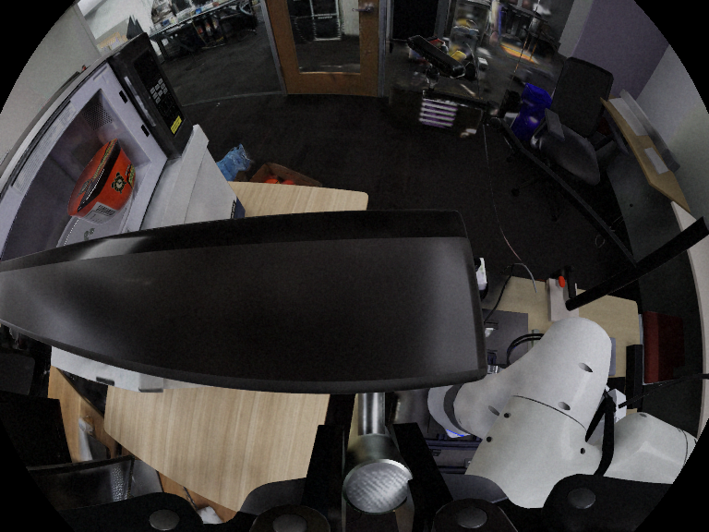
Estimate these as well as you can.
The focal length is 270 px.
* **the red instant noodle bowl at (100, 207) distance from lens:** 255 millimetres
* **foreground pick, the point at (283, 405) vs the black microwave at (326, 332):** the black microwave at (326, 332)
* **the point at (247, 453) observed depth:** 479 millimetres
